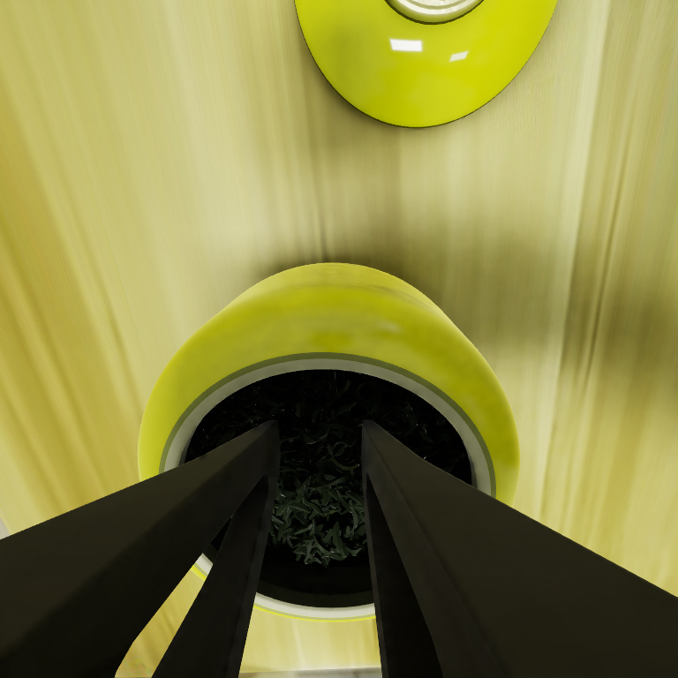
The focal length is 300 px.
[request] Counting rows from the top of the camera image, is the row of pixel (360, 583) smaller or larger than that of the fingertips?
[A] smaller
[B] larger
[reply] [B]
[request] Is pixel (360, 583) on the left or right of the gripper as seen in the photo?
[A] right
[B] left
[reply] [A]
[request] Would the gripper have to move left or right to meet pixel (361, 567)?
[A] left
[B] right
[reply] [B]
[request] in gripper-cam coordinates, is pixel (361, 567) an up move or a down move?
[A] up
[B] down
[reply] [B]
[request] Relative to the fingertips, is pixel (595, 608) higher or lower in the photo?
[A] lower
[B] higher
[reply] [A]
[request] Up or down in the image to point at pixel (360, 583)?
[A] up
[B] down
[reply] [B]
